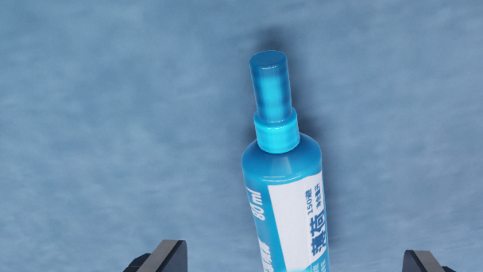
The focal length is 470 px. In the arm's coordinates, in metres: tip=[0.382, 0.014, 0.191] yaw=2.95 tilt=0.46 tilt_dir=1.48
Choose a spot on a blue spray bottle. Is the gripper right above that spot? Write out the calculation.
Blue spray bottle: pixel (291, 237)
Going straight down, the gripper lands at: (288, 109)
Offset right in the picture ≈ 0.004 m
Offset up in the picture ≈ -0.074 m
Picture right, in the arm's axes = (cos(yaw), sin(yaw)) = (cos(2.95), sin(2.95)) = (-0.982, 0.190)
Picture up, in the arm's axes = (-sin(yaw), cos(yaw)) = (-0.190, -0.982)
Move = offset right × picture right + offset up × picture up = 0.004 × (-0.982, 0.190) + (-0.074) × (-0.190, -0.982) = (0.010, 0.073) m
New position = tip + move = (0.382, 0.014) + (0.010, 0.073) = (0.392, 0.087) m
Length of the move = √(0.010² + 0.073²) = 0.074 m
Lined up (within 0.02 m)? 0.074 ≥ 0.02, so no
